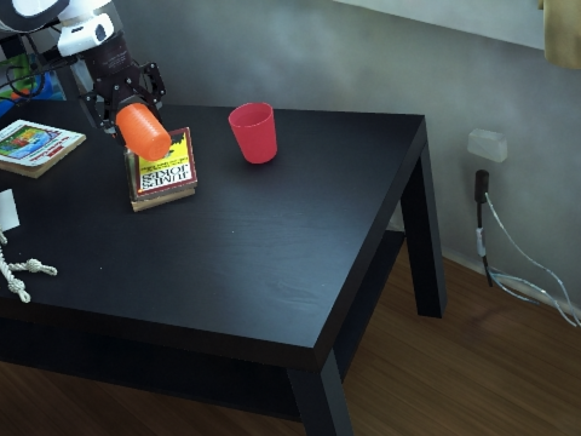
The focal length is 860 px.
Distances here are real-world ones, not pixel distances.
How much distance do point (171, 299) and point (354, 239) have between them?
0.281 metres

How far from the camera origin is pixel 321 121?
153.4 centimetres

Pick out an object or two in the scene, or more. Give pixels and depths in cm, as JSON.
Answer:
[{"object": "red cup", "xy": [260, 120], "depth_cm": 147.8}, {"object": "orange cup", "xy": [133, 122], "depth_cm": 141.1}, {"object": "white book", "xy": [40, 142], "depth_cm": 165.9}, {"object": "white rope", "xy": [19, 287], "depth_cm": 131.1}]

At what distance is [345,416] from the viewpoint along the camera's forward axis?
1.249 m

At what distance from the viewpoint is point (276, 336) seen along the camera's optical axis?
44.89 inches

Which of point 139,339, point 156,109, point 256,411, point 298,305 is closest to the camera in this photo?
point 298,305

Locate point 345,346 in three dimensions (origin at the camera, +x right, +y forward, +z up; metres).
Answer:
(0.091, 1.413, -0.212)

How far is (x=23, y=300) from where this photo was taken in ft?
4.245

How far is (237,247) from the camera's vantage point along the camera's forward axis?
1.303 m

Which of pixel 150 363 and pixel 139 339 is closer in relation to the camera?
pixel 139 339

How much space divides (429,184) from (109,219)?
56.9cm

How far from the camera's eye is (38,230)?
144.6 cm

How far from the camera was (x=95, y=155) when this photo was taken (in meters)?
1.602

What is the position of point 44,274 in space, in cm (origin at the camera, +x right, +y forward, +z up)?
(-38.8, 134.8, -8.9)

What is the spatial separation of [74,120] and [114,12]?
427mm

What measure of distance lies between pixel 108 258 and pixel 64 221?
0.155 metres

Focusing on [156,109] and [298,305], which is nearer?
[298,305]

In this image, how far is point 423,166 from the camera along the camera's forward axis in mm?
1503
